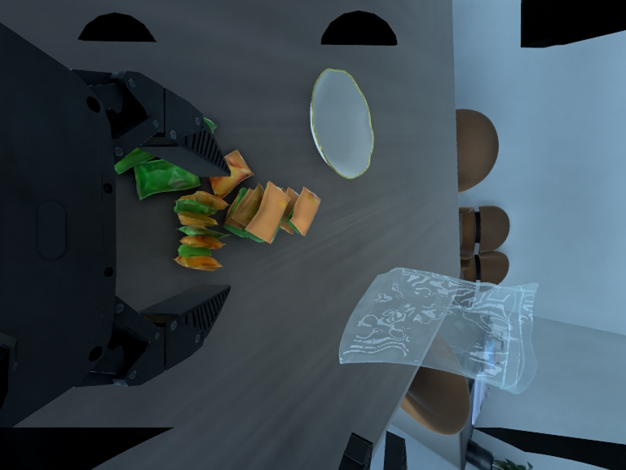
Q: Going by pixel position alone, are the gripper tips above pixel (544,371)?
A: Yes.
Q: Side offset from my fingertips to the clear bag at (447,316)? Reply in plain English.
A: Close to 26.1 cm right.
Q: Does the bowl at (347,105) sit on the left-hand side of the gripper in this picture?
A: no
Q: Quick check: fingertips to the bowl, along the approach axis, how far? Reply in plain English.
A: That'd be 18.4 cm.
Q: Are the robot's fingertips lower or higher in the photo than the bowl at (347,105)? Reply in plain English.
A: The robot's fingertips are lower in the photo.
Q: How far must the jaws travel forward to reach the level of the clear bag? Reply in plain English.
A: Something like 11.7 cm.
